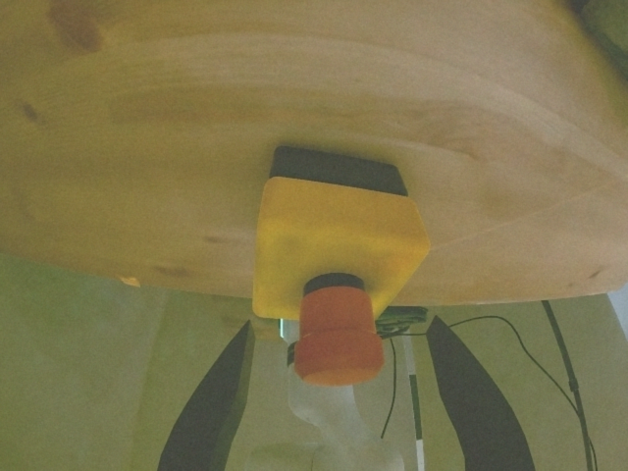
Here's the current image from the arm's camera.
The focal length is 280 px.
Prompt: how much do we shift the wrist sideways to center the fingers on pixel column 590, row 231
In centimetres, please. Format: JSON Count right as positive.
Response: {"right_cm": 28.8}

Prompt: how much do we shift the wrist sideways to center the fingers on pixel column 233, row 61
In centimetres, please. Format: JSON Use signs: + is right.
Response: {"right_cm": -4.9}

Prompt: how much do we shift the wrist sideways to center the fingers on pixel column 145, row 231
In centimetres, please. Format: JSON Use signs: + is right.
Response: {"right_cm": -14.6}

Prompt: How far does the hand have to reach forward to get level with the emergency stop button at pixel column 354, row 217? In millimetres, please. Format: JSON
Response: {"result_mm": 26}

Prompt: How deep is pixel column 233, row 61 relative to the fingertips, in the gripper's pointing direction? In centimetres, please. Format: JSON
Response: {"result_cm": 7.0}

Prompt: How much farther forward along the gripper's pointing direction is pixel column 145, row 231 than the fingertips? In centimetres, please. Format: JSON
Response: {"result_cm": 9.1}

